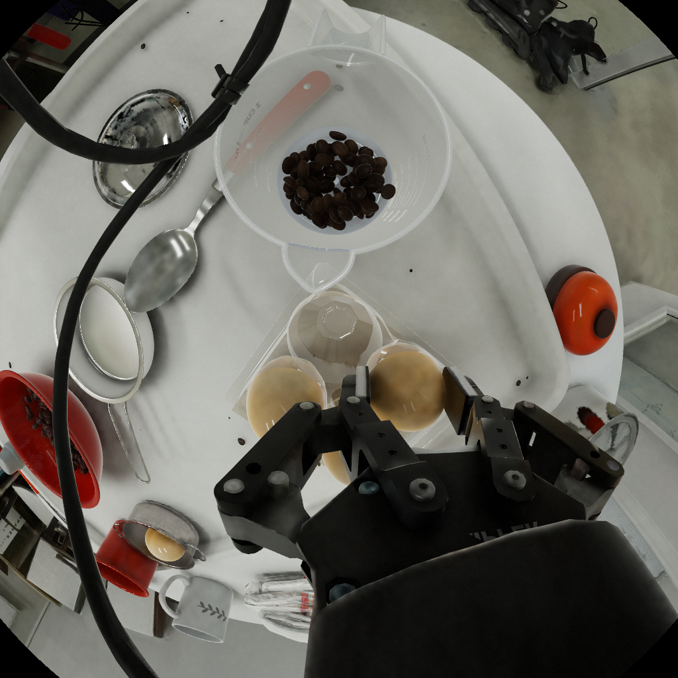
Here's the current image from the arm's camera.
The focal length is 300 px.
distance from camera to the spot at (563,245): 18 cm.
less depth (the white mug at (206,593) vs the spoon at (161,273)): The spoon.
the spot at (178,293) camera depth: 19 cm.
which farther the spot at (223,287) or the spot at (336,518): The spot at (223,287).
